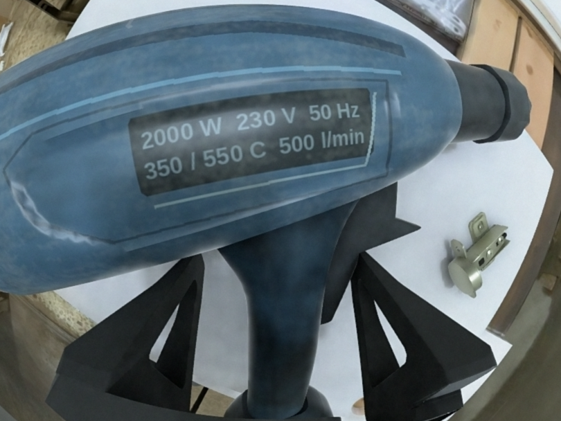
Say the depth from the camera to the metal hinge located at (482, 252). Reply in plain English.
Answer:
Roughly 16.0 cm from the viewpoint.
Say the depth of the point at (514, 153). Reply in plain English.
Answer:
Roughly 16.8 cm from the viewpoint.
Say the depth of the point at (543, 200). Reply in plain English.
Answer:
Roughly 17.8 cm from the viewpoint.
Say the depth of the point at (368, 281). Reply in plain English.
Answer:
Roughly 9.6 cm from the viewpoint.
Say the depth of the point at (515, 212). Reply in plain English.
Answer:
Roughly 17.7 cm from the viewpoint.
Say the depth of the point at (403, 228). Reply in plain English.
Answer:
Roughly 10.9 cm from the viewpoint.
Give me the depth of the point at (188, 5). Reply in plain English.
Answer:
13.8 cm.
